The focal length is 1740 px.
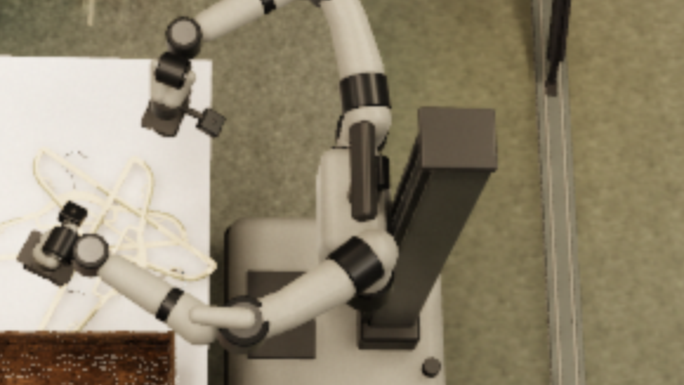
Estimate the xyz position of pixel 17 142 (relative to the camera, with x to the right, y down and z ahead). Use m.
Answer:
(-0.637, -0.097, 3.412)

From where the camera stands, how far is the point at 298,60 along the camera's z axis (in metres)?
4.25

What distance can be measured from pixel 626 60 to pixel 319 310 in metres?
1.66

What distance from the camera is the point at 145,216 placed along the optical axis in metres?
3.37

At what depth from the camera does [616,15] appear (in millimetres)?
4382

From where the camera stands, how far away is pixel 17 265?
10.906ft

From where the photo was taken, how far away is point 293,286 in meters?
2.94

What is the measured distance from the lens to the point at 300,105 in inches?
165.60

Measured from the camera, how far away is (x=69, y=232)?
295.4cm

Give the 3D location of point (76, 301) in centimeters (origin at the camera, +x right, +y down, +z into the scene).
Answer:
(-50.6, 20.7, 331.2)

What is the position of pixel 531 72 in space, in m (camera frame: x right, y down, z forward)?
(0.467, -0.296, 4.302)

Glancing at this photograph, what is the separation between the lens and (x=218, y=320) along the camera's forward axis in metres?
2.88

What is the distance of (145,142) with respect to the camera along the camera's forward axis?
135.43 inches

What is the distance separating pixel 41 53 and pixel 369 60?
1.34 meters

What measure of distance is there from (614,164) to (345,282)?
146.1cm

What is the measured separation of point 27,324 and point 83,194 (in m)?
0.28

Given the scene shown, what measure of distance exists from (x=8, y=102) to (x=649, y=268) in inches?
63.13

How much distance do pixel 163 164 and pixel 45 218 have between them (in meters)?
0.26
